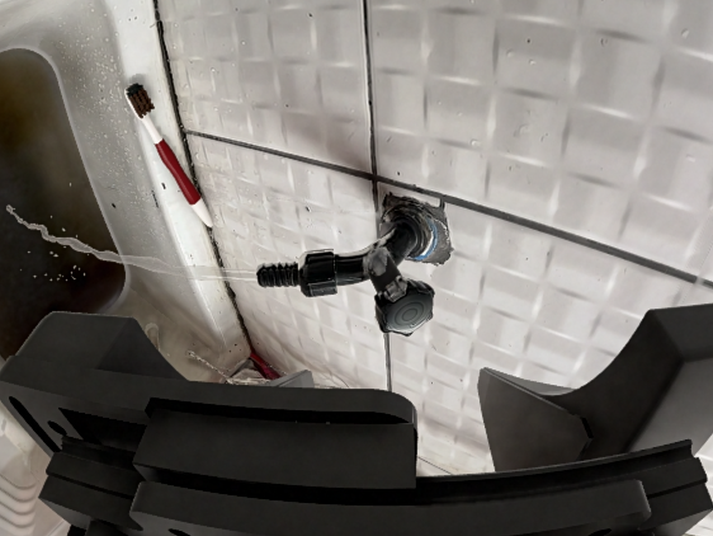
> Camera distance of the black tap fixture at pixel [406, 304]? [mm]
203 millimetres.
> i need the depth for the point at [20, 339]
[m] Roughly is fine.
0.46 metres.
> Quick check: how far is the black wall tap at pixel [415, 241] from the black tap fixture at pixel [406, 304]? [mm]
67 millimetres.
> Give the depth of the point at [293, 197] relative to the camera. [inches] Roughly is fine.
13 inches.
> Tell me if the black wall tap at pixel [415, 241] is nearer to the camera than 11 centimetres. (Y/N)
N.
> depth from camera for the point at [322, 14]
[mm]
218 millimetres.
